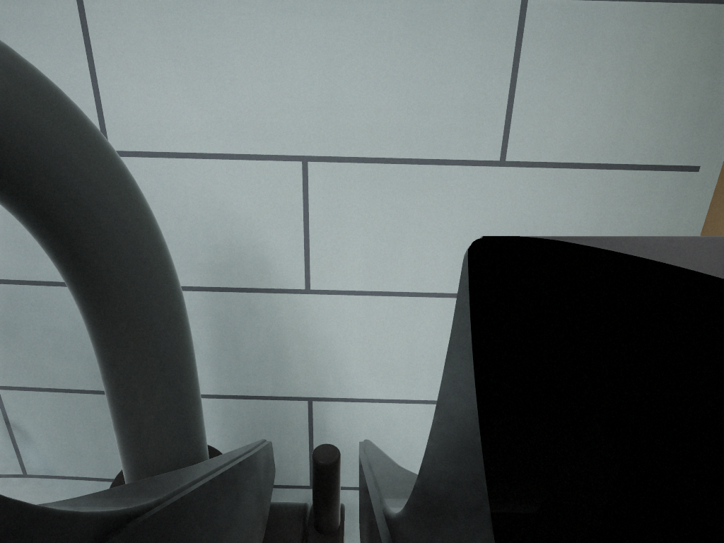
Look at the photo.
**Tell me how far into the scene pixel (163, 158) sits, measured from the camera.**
128 millimeters

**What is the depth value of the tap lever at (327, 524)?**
138 millimeters

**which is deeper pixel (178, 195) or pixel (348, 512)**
Pixel (348, 512)

